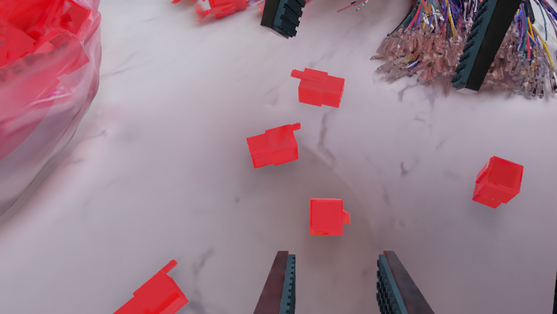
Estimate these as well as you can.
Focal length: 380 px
Query: Distance of point column 490, row 2 from the lens? Reply in plain English.
Result: Looking through the camera, point column 490, row 2 is about 12.3 cm away.
Query: how far the loose red housing located at column 163, row 297 from the red plastic connector housing located at column 321, row 94
Reply in plain English.
Result: The estimated distance from the red plastic connector housing located at column 321, row 94 to the loose red housing located at column 163, row 297 is 14.9 cm.
Query: For this image, is the camera closer to the red plastic connector housing located at column 321, row 94 or not, when compared with the loose red housing located at column 163, row 297? Return a boolean.
Result: False
Query: Identify the one closer to the camera: point column 134, row 300 or point column 550, row 19. Reply in plain English.
Result: Looking at point column 134, row 300 and point column 550, row 19, the camera sits closer to point column 134, row 300.
